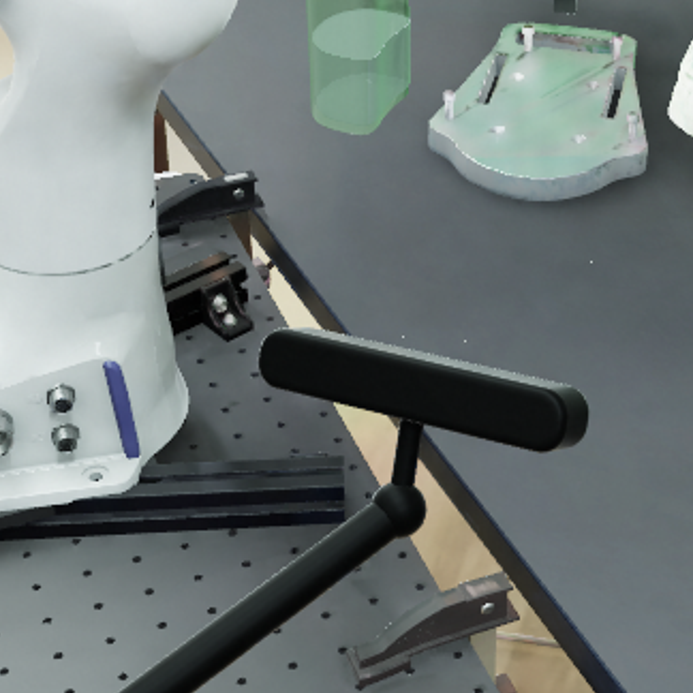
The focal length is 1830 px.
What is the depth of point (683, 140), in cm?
161.6
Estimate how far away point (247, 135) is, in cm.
158.4
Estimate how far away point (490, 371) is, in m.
0.874
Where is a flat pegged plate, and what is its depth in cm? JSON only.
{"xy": [561, 152], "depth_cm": 154.1}
